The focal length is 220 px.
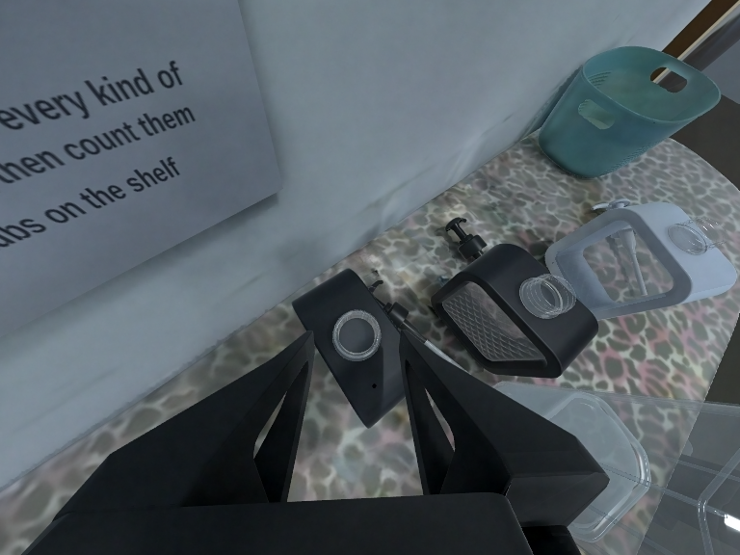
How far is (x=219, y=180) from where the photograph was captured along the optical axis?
10.5 centimetres

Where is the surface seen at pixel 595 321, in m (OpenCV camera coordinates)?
(0.164, 0.032, 0.159)

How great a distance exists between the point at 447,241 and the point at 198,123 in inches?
10.93

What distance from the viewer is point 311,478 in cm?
19.6

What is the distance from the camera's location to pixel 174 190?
9.6 centimetres

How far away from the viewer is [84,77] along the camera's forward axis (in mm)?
62

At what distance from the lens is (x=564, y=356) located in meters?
0.148

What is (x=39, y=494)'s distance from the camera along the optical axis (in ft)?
0.589

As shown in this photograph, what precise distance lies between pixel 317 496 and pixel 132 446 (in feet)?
0.724

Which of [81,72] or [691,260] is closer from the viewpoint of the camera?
[81,72]

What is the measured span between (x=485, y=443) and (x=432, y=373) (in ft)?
0.088

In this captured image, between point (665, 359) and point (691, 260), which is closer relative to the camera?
point (691, 260)

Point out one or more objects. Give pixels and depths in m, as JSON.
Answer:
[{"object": "white square dispenser", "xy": [686, 267], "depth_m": 0.181}, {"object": "teal plastic basket", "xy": [594, 139], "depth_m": 0.316}, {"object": "black square dispenser", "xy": [372, 361], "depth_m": 0.136}]

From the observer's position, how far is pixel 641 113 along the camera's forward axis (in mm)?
388

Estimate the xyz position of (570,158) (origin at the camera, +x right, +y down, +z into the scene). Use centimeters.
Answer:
(32.2, -19.1, 35.1)

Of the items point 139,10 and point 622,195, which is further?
point 622,195

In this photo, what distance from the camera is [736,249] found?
33.1cm

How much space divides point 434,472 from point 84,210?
160 mm
